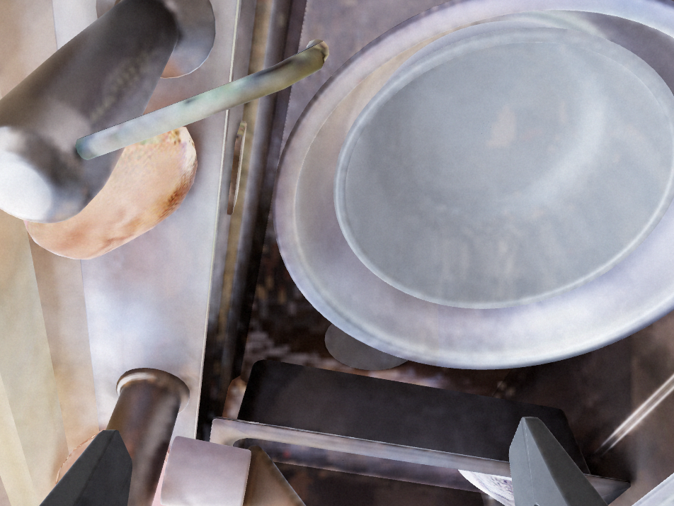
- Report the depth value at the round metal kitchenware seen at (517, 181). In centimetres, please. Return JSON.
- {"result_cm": 53.5}
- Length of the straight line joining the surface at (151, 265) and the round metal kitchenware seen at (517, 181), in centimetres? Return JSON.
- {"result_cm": 34.2}
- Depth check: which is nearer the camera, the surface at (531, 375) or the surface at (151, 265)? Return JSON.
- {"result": "surface at (151, 265)"}
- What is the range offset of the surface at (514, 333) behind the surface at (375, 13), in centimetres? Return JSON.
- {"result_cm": 9.0}
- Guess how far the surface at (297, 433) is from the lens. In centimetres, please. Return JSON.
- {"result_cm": 47.3}
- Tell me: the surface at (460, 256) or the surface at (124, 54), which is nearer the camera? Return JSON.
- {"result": "surface at (124, 54)"}
